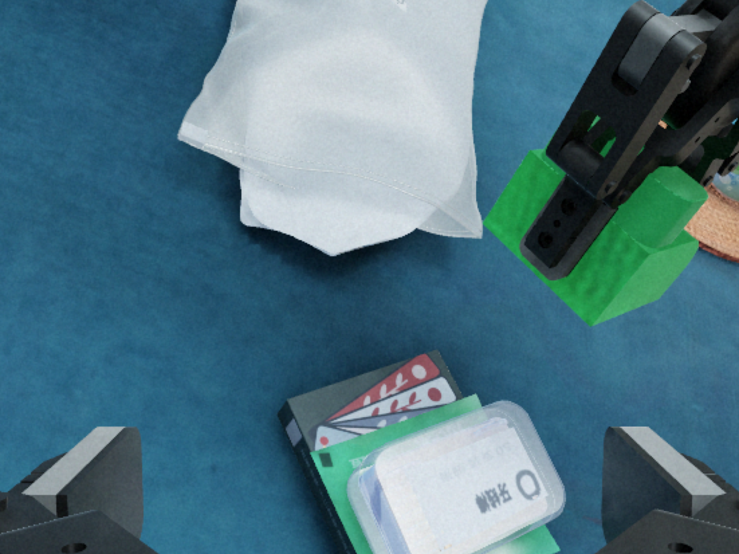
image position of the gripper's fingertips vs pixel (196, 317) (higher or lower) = lower
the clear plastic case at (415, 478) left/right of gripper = right
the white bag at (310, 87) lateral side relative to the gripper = left
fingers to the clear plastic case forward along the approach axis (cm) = 19.0
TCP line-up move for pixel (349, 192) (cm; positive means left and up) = [+1.1, +5.1]
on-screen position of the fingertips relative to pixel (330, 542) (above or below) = above
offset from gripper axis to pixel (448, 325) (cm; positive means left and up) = [-4.7, -2.6]
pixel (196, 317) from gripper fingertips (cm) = 28.3
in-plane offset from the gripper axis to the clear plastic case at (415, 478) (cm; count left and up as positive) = [-1.9, -7.0]
